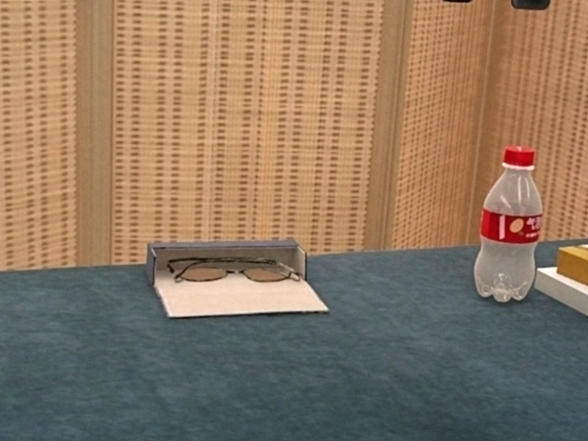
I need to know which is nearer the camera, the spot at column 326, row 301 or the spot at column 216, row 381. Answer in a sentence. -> That's the spot at column 216, row 381.
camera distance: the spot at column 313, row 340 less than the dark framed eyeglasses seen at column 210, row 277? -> yes
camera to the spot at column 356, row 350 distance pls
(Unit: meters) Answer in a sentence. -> I'd estimate 0.878 meters.
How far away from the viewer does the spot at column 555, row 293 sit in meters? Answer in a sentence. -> The camera is 1.048 meters from the spot at column 555, row 293.
